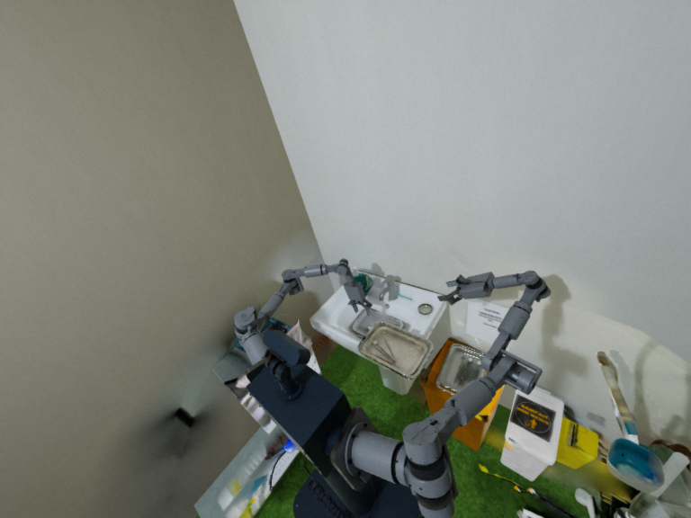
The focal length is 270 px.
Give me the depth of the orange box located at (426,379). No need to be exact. About 5 ft from the camera.
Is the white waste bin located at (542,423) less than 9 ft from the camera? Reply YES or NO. YES
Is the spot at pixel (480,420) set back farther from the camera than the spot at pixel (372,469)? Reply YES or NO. YES
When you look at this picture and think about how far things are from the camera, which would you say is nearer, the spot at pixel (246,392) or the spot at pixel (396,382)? The spot at pixel (246,392) is closer.
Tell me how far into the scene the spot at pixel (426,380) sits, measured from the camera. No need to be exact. Estimated at 5 ft.
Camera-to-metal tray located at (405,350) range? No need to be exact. 4 ft or so.
